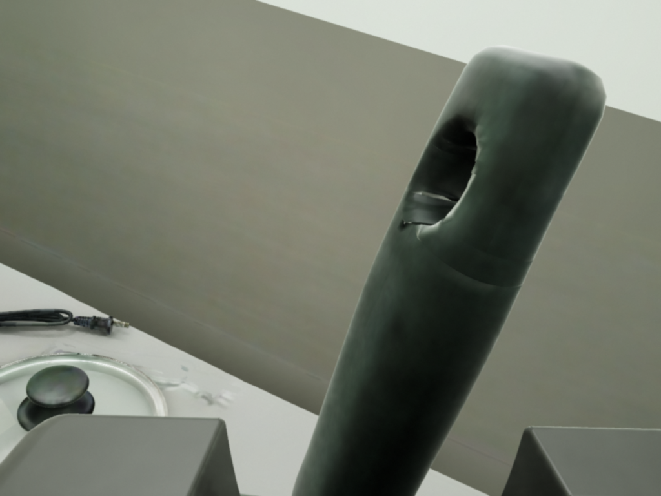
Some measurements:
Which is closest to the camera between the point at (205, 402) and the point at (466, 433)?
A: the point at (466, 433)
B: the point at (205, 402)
B
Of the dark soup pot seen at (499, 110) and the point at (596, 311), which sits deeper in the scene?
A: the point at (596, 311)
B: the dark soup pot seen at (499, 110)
A
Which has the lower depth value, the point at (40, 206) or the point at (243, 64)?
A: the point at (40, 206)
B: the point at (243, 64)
B
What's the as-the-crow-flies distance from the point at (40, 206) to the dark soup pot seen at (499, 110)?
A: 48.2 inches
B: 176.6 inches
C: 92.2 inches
A
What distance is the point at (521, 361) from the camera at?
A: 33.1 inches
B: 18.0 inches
A
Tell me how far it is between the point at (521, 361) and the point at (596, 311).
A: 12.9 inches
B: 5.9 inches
B
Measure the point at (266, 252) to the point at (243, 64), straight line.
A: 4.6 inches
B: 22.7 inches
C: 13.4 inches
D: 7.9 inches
C
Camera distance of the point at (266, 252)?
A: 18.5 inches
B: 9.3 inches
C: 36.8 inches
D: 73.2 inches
C
